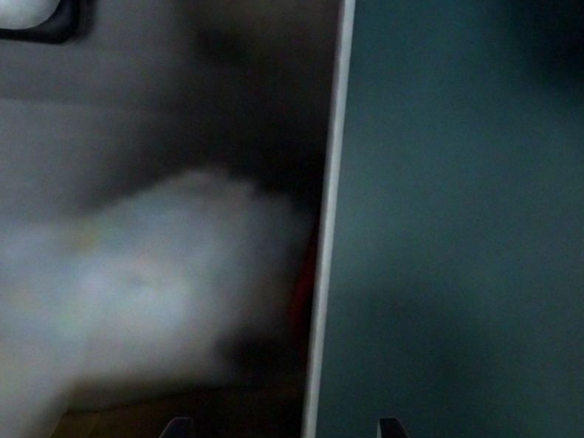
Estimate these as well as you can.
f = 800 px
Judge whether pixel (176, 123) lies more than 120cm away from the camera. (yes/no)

No

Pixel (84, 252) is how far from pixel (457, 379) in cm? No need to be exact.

It's about 75cm.

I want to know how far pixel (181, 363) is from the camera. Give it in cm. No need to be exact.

Around 92cm.

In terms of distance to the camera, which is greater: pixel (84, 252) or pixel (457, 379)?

I'd go with pixel (84, 252).

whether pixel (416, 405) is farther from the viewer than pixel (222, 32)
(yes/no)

No

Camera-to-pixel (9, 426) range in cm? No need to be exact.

About 91cm.

